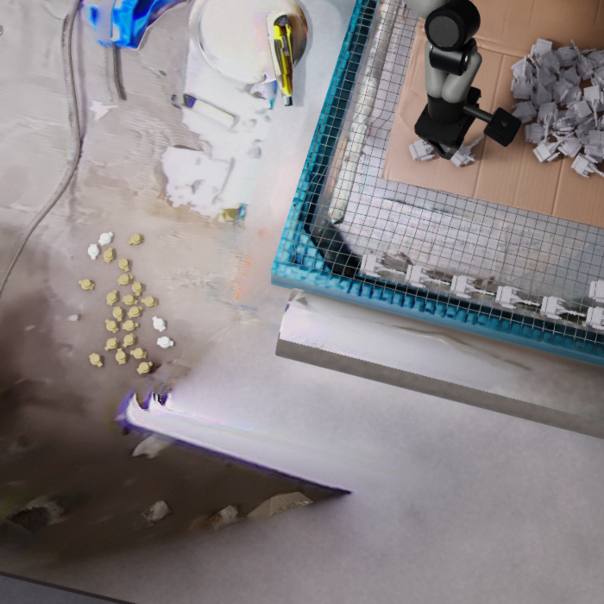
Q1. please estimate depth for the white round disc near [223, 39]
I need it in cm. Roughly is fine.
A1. 295

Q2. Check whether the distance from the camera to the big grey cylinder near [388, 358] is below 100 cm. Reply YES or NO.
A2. NO

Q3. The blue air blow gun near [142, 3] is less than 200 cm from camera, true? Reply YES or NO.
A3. NO

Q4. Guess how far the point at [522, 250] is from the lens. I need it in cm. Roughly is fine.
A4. 288

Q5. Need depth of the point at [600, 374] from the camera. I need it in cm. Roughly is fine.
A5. 273

